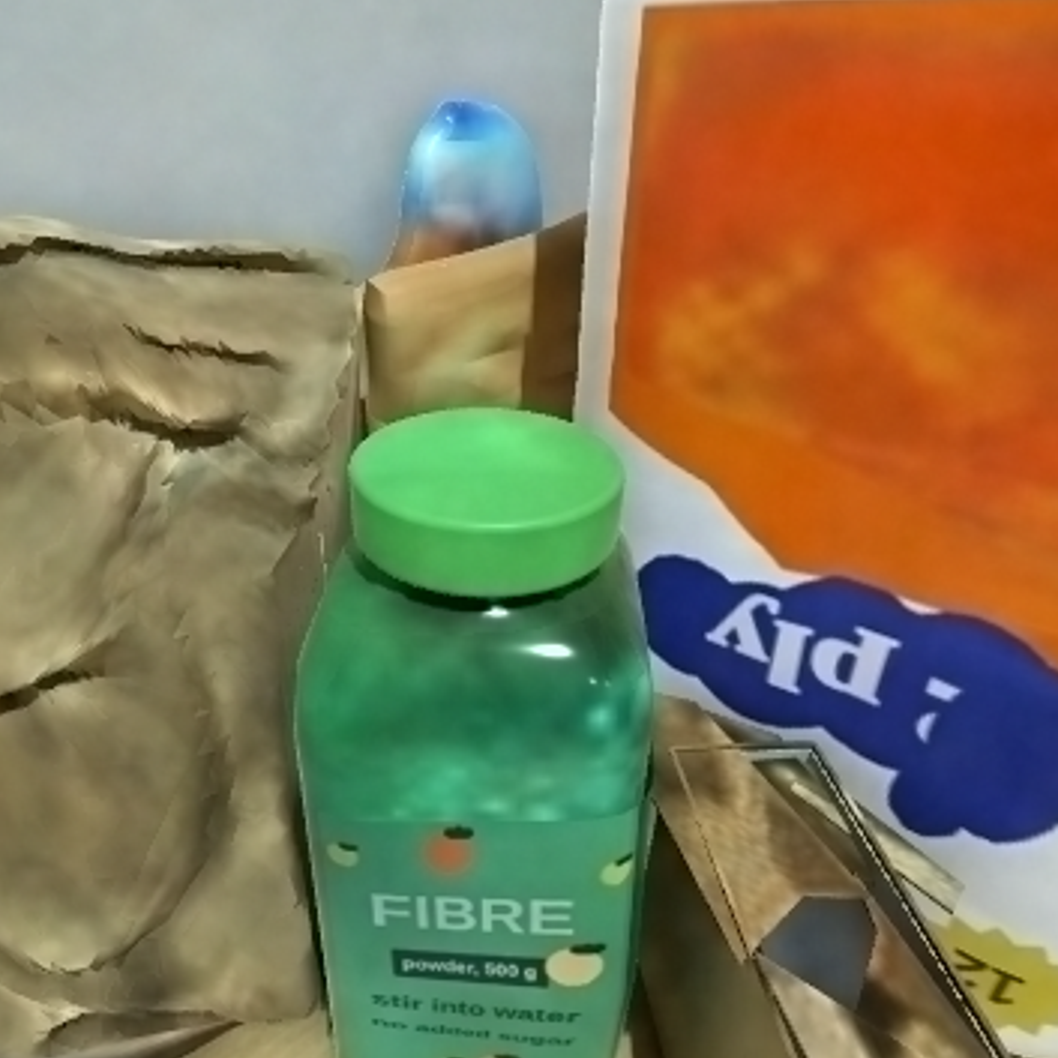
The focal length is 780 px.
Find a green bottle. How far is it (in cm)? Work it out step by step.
Location: (409, 735)
Edge pixels: (306, 828), (647, 828)
Size in pixels = 647 − 306 = 341 px
Real size ≈ 7.3 cm
Distance from the camera = focal length × real size / size in pixels = 780 × 7.3 / 341 = 16.7 cm
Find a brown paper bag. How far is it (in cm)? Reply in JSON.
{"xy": [151, 490], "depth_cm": 20.7}
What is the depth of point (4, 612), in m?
0.191
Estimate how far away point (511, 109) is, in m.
0.355
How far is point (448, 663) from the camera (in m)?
0.150
